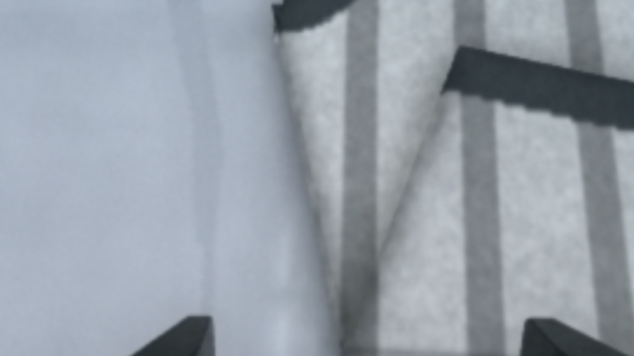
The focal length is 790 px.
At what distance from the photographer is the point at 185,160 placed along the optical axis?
188mm

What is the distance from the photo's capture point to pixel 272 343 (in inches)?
6.67

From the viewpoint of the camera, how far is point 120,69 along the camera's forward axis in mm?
199

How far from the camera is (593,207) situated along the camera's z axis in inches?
6.93

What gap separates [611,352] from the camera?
3.83 inches

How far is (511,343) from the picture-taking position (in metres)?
0.162

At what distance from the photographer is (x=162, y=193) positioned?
0.605 feet

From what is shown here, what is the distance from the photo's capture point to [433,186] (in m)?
0.177

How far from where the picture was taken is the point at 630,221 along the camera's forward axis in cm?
17.5

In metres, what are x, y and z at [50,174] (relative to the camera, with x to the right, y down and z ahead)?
(-0.064, -0.001, 0.185)

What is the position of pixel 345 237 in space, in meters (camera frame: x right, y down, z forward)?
(0.006, 0.014, 0.175)

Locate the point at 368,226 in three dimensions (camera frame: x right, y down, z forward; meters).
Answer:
(0.011, 0.011, 0.177)
